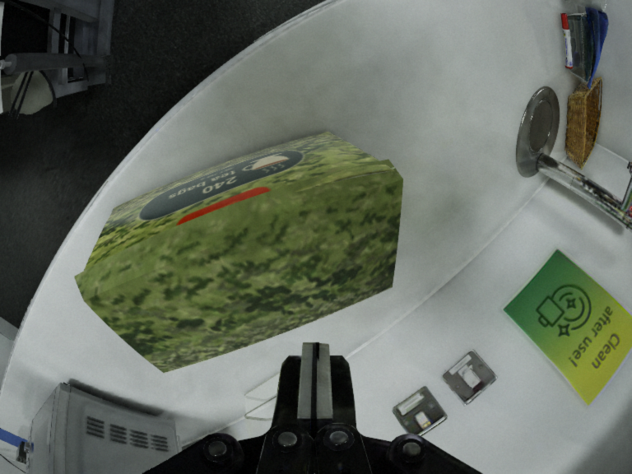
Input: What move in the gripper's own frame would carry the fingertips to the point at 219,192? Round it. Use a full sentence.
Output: The end effector reaches the point at 219,192 with its fingertips after moving 7 cm to the left, 5 cm up and 12 cm forward.
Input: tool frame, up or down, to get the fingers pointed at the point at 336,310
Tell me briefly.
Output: Shift down.
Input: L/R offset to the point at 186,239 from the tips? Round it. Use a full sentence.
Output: The lateral offset of the point at 186,239 from the gripper fingertips is 8 cm to the left.
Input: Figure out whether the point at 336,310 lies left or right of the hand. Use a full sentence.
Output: In the photo, the point at 336,310 is found to the right of the gripper.
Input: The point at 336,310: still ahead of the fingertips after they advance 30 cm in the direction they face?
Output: No.
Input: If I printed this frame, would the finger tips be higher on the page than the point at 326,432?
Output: Yes.
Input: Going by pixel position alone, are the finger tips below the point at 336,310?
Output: Yes.
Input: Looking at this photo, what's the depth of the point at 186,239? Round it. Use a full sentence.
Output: As far as I can tell, the point at 186,239 is 16 cm from the camera.
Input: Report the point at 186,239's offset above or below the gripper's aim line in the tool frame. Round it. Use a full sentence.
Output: The up/down move of the end effector in its own frame that lines it up with the point at 186,239 is 3 cm up.
